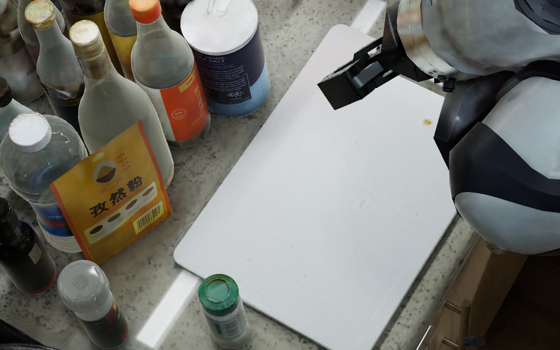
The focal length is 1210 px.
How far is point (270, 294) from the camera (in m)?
1.315
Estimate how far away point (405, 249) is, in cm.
132.6
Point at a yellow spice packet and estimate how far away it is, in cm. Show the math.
Position in the image: (97, 207)
Endpoints: (69, 227), (158, 166)
Size in pixels = √((158 − 69)² + (227 − 166)²) = 108 px
Physical size ≈ 11.7 cm
Depth = focal length × physical size / size in pixels = 1210 × 11.7 / 108 = 131.1 cm
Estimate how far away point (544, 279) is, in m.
2.207
